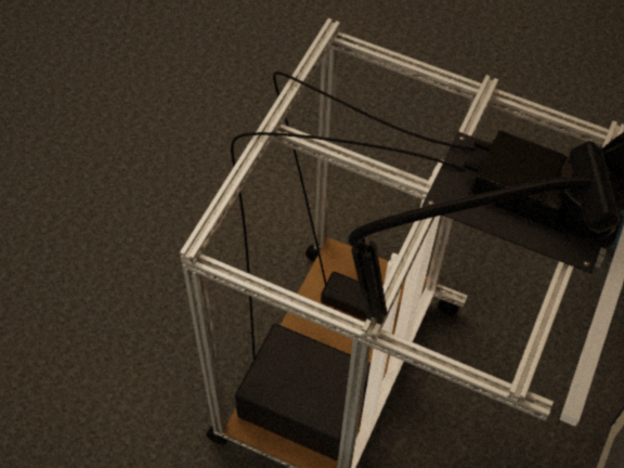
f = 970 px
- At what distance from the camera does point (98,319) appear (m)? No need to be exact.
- 2.0 m
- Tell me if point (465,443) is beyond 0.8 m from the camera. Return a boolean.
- true
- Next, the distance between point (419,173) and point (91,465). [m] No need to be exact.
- 0.9 m
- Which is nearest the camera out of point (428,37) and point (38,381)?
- point (38,381)
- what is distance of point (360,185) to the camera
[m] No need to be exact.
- 2.2 m
